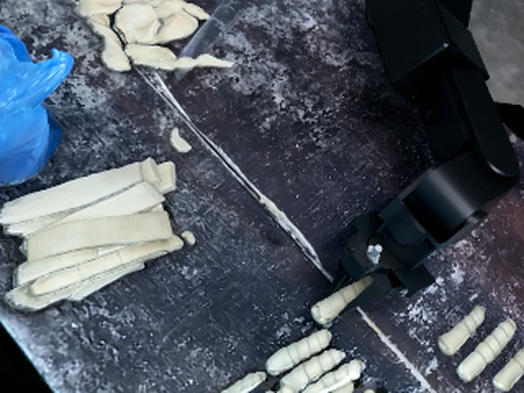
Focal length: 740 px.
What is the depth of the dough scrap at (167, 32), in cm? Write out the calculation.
Real size ≈ 8.5 cm
Opposite edges: (144, 45), (194, 18)
Apparent size = sqrt((194 - 144)^2 + (45 - 18)^2) = 57 px
Distance from the camera = focal length * real size / apparent size = 740 * 8.5 / 57 = 110.4 cm
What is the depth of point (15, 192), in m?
0.914
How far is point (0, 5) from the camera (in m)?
1.037
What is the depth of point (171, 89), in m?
1.013
